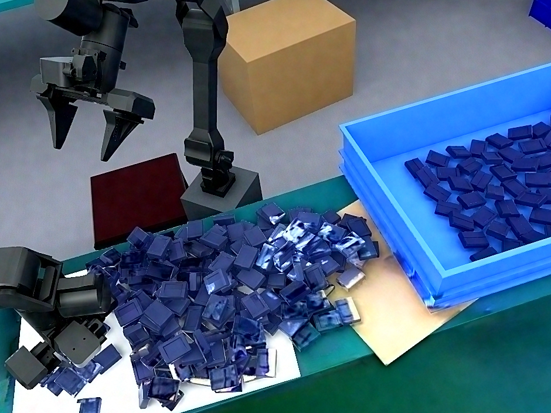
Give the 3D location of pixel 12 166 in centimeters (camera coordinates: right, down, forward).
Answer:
(-139.2, -21.1, 236.0)

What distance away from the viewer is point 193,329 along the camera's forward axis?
2.707 ft

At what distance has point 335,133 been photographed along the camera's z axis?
228.9 cm

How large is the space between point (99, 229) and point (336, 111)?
4.605 ft

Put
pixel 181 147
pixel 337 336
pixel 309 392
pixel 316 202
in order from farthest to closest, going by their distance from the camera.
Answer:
pixel 181 147 > pixel 316 202 > pixel 337 336 > pixel 309 392

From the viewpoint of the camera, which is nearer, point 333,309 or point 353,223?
point 333,309

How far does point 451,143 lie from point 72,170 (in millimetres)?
1860

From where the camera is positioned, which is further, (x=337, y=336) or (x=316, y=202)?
(x=316, y=202)

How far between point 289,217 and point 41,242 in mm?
1487

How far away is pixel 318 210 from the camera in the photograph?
40.55 inches

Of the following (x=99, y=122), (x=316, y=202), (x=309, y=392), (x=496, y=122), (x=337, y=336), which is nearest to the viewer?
(x=309, y=392)

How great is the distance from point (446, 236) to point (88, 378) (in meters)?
0.72

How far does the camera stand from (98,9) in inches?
23.19

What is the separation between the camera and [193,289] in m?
0.86

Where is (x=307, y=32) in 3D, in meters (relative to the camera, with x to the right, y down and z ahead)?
(0.142, -0.788, 2.118)

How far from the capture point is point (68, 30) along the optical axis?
0.58 metres

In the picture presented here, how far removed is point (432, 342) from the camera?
0.82m

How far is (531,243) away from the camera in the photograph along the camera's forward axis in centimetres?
77.1

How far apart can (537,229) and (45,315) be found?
898 mm

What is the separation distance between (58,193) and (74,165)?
190mm

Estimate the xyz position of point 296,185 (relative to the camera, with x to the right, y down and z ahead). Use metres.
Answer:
(0.094, -0.094, 2.089)

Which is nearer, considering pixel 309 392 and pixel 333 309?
pixel 309 392

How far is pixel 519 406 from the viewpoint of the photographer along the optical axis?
74.9cm
